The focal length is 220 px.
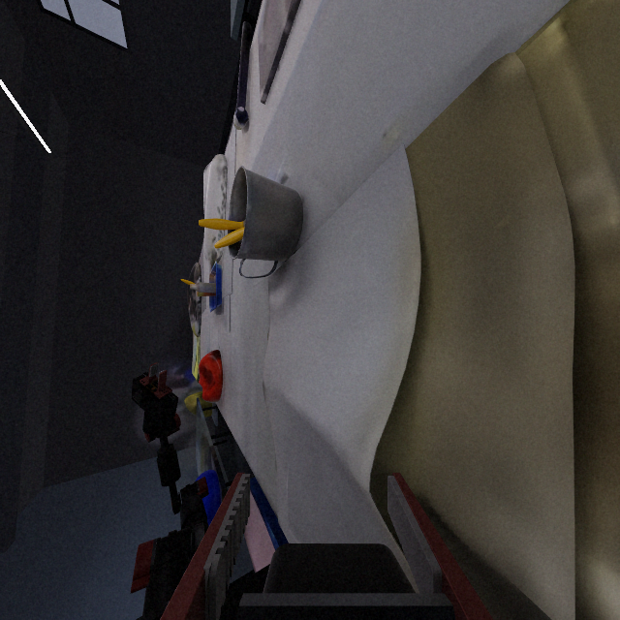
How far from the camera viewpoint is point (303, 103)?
35.2 cm

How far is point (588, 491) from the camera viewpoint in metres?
0.070

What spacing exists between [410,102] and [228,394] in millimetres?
939

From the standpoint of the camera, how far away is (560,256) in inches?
3.96

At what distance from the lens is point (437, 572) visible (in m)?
0.070

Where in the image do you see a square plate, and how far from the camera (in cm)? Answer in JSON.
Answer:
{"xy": [277, 15], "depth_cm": 42.4}

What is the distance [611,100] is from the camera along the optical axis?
0.305 ft

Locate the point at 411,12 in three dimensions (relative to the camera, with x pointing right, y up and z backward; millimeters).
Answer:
(88, 258, -188)

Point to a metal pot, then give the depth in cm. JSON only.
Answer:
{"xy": [279, 227], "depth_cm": 32.5}

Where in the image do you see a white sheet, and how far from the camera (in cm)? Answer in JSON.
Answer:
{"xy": [363, 263], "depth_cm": 22.1}

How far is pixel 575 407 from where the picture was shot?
82 millimetres

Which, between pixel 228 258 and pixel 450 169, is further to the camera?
pixel 228 258

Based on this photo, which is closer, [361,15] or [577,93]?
[577,93]

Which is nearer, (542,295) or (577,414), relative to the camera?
(577,414)

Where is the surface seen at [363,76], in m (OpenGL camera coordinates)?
(0.059, 0.255, -0.236)

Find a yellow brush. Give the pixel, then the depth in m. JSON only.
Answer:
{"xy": [210, 222], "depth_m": 0.385}

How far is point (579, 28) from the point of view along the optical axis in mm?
99

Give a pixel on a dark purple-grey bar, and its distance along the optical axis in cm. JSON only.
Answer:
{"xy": [244, 54], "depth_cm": 62.6}

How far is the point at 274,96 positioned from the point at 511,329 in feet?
2.014

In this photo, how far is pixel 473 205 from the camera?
0.139 meters

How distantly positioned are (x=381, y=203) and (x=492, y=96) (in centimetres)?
8.9

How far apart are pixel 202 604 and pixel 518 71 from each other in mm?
269
